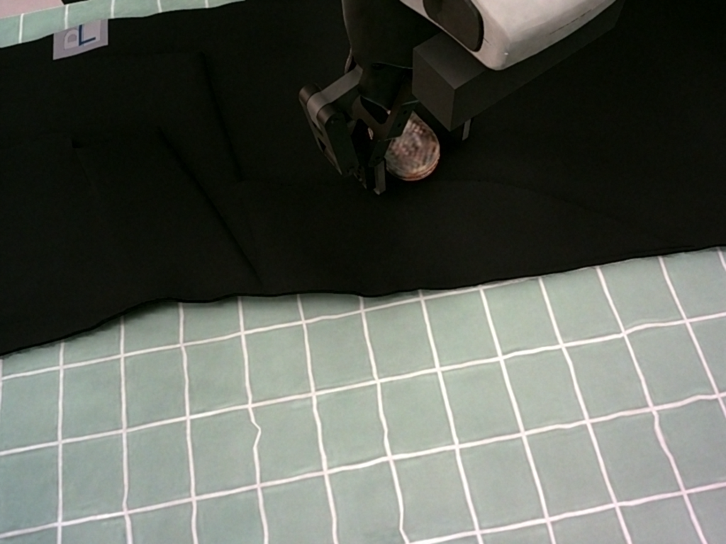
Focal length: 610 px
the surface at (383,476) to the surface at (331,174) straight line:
7.9 inches
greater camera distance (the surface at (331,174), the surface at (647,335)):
the surface at (331,174)
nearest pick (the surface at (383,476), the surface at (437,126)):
the surface at (383,476)
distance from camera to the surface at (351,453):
13.6 inches
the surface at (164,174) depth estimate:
16.4 inches
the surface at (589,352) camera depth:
14.2 inches
